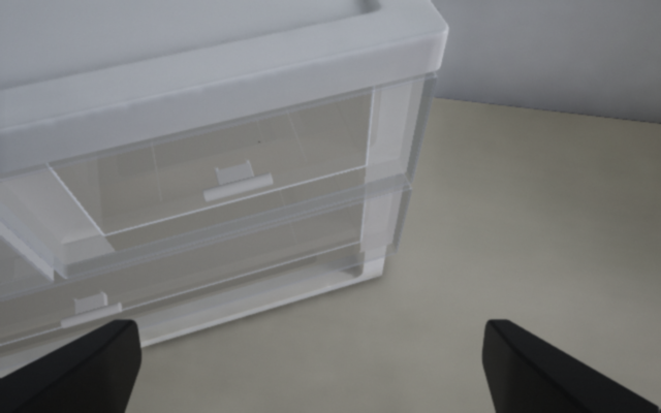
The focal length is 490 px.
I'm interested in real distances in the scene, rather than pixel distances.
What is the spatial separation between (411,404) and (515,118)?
0.287 metres

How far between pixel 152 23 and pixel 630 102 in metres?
0.438

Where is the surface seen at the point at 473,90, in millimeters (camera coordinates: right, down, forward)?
(138, -112, 473)

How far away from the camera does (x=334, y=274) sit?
0.370m

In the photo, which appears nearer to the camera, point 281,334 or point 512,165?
point 281,334

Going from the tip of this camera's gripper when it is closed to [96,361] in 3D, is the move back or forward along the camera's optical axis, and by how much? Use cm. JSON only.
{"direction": "back", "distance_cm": 1.9}

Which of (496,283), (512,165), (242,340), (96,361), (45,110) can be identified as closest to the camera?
(96,361)

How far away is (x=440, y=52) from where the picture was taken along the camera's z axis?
179 millimetres

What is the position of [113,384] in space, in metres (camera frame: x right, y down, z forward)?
(-0.039, 0.032, 0.087)

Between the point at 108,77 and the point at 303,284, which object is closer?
the point at 108,77

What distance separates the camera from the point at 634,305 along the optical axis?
0.364 metres

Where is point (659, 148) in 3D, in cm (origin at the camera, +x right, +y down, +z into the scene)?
(30.0, -5.3, 44.7)

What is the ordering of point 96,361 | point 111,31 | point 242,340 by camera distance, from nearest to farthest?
point 96,361
point 111,31
point 242,340

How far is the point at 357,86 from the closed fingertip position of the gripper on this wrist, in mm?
108

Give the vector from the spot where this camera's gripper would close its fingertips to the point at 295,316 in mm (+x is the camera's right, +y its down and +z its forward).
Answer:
(-22, 53, 261)

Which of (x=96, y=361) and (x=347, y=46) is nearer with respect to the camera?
(x=96, y=361)

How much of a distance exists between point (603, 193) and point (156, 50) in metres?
0.387

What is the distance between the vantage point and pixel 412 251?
0.391 metres

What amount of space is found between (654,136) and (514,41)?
0.165 metres

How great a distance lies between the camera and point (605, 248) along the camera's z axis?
39.0 centimetres

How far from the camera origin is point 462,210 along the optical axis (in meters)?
0.412

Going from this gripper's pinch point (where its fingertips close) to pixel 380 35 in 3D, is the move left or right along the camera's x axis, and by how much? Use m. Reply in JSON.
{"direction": "right", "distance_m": 0.021}

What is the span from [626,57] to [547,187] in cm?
12.6

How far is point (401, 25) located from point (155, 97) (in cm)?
8.8

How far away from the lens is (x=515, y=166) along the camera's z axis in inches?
17.20

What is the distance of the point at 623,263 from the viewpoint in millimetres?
383

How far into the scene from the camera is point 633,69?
1.390 ft
